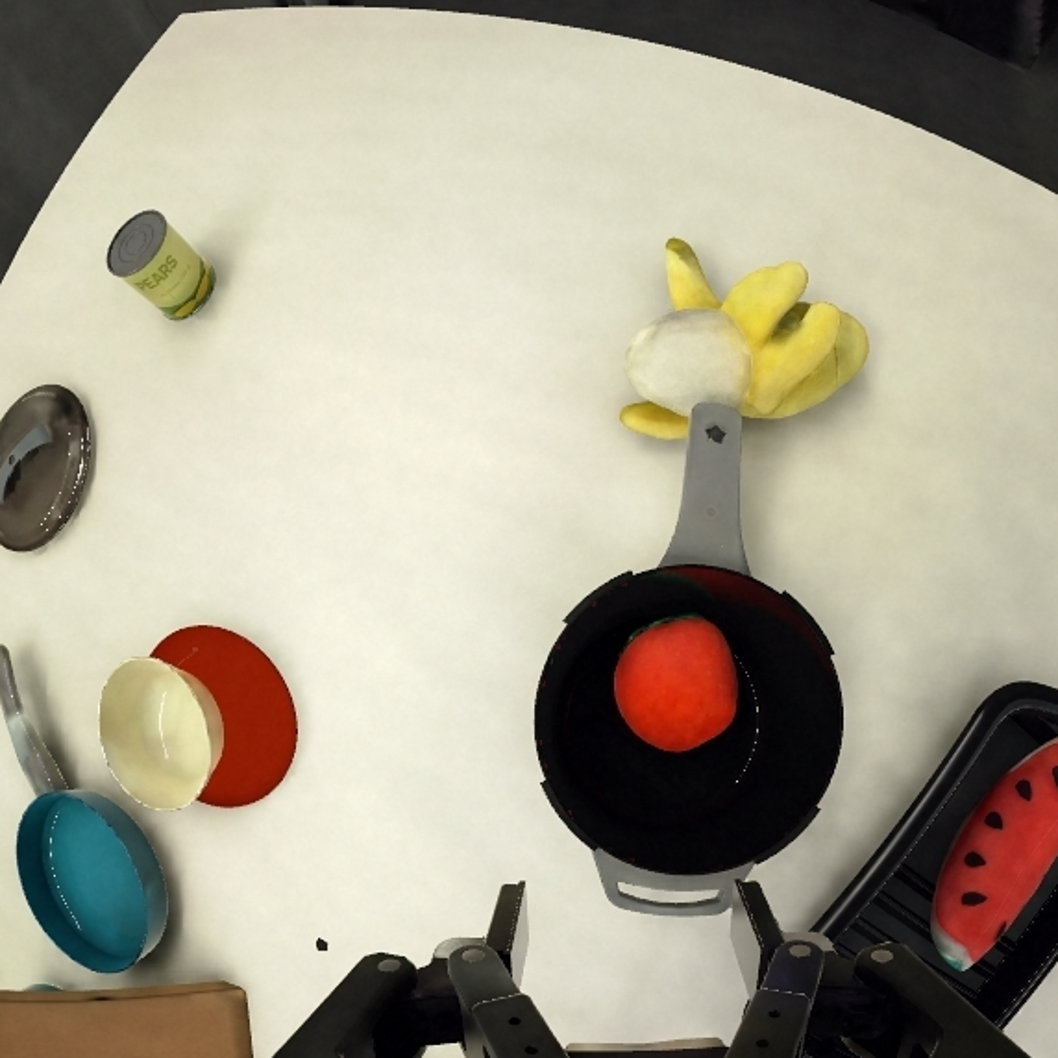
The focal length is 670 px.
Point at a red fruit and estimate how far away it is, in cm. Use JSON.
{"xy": [690, 679], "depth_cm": 26.0}
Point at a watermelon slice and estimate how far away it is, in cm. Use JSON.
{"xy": [975, 862], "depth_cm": 26.4}
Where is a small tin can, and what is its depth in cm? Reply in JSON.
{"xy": [182, 289], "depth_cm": 32.2}
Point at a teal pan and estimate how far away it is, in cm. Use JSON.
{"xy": [100, 877], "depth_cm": 29.2}
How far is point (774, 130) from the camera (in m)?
0.367
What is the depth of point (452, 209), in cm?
35.6
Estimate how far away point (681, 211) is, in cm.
35.6
